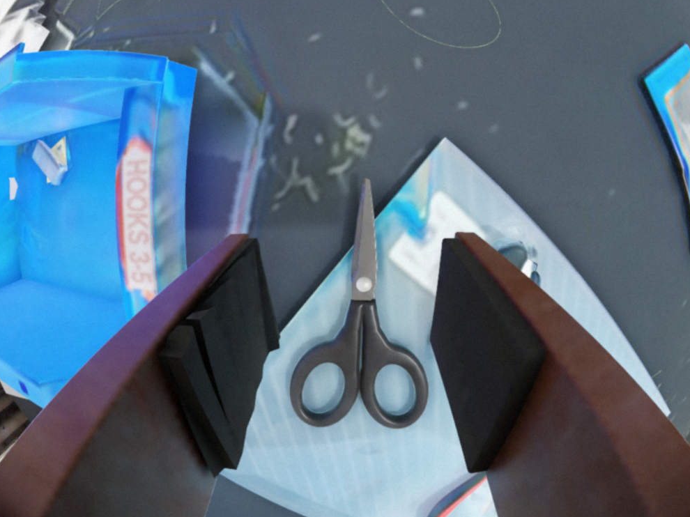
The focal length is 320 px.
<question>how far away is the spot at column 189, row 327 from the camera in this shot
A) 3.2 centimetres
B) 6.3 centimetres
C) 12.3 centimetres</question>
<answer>A</answer>
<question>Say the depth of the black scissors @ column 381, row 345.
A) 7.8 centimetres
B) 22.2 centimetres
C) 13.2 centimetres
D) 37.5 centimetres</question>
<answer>C</answer>
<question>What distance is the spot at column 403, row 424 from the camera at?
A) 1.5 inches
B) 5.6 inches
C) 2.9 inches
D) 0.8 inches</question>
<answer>B</answer>
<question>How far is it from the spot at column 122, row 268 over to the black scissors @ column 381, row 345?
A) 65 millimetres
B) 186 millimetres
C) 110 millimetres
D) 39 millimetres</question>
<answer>C</answer>
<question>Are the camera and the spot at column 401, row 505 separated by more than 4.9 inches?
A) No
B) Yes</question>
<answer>B</answer>
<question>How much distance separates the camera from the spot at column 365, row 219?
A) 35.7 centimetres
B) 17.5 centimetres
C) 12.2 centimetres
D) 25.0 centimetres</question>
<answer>C</answer>
